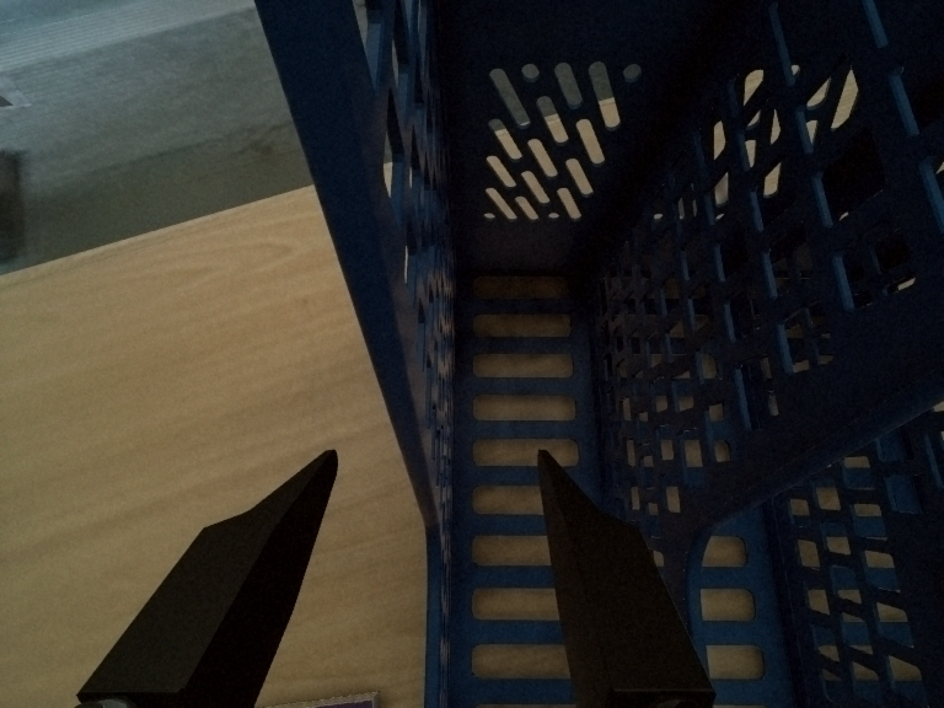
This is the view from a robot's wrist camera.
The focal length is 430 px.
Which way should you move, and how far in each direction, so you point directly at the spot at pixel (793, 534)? right: 159 millimeters and down: 92 millimeters
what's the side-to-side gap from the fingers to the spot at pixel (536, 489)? right: 43 millimeters
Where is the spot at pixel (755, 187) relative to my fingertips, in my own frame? right: 79 millimeters, up: 61 millimeters and forward: 23 millimeters
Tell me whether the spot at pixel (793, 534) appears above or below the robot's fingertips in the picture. below
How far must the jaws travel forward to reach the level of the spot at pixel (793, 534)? about 61 millimeters
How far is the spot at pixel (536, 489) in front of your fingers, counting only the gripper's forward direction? about 91 millimeters
